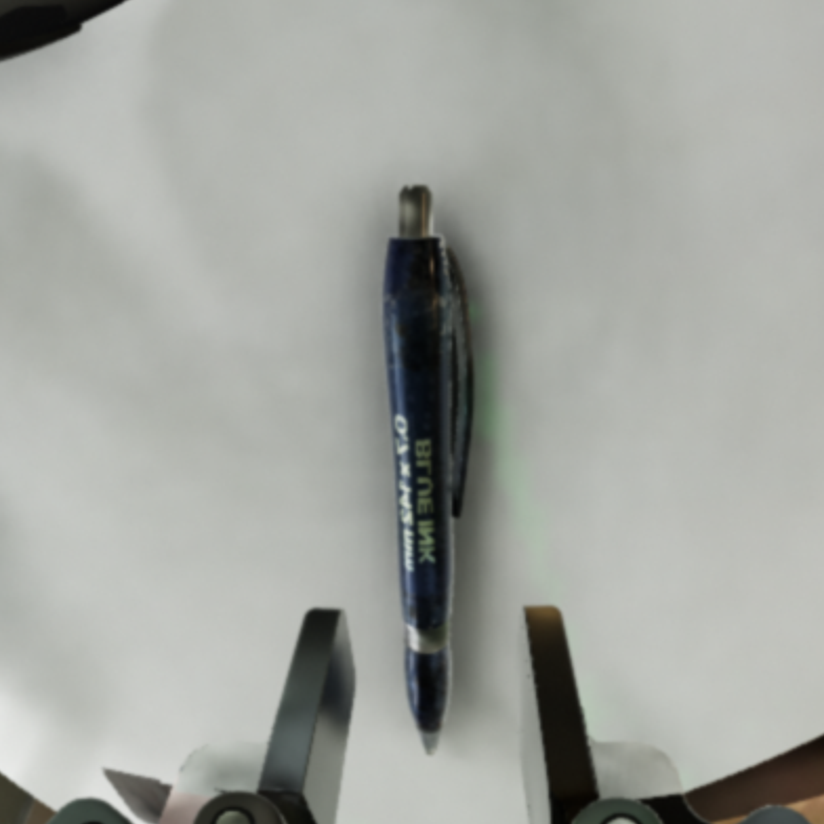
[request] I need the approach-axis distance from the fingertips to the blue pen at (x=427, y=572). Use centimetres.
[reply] It's 1.2 cm.
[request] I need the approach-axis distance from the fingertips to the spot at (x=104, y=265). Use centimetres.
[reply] It's 2.2 cm.
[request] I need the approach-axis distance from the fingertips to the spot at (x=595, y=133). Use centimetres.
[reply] It's 2.2 cm.
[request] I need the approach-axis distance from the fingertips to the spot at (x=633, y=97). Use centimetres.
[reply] It's 2.2 cm.
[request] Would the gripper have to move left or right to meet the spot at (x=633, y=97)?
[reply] Right for the spot at (x=633, y=97).
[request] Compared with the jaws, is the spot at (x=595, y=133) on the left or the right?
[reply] right
